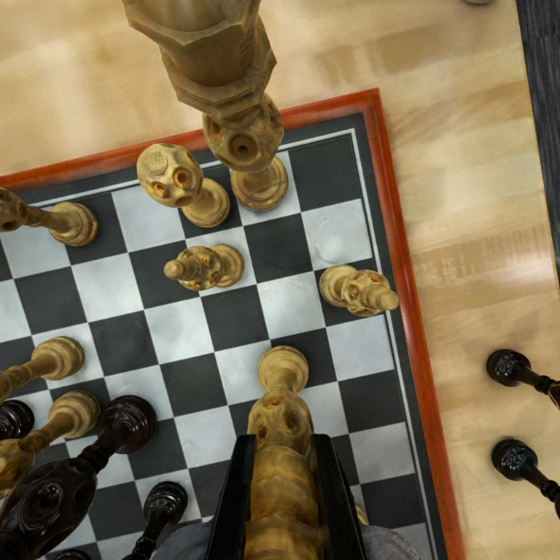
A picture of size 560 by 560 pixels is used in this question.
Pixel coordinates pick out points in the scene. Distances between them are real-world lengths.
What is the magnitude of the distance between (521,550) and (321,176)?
35.0 cm

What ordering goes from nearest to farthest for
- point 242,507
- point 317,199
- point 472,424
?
point 242,507 < point 317,199 < point 472,424

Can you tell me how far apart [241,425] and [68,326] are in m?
0.138

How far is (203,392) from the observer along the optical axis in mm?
150

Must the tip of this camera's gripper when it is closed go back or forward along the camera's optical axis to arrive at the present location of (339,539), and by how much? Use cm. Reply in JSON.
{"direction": "back", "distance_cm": 3.2}

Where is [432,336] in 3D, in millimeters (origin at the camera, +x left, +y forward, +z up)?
(-120, 169, -45)

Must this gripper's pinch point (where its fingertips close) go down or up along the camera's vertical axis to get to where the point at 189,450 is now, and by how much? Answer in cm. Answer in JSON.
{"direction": "down", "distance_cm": 5.7}

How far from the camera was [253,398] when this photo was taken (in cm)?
15.0

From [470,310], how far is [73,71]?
13.64 inches

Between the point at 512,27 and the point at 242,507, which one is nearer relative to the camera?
the point at 242,507

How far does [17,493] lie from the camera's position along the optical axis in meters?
0.088

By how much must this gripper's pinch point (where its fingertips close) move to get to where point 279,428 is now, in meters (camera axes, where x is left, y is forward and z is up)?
(0.002, 0.008, 0.006)

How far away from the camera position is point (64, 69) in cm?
15.4

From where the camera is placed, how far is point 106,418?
138mm

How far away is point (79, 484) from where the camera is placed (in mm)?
97

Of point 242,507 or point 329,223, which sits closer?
point 242,507

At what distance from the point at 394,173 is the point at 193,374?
0.636ft

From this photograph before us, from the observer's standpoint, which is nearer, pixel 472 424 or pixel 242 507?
pixel 242 507

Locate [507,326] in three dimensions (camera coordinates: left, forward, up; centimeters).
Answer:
(-17.9, 16.8, -3.7)

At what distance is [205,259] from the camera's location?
0.317 feet

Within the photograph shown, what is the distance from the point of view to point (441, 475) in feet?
0.505

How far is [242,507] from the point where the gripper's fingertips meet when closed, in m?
0.029

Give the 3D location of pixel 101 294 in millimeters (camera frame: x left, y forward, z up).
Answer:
(121, 145, -10)

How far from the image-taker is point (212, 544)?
0.045m

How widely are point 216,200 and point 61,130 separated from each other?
0.456ft

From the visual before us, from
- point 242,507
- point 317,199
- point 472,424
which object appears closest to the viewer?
point 242,507

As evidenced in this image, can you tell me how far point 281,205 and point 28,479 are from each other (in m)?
0.184
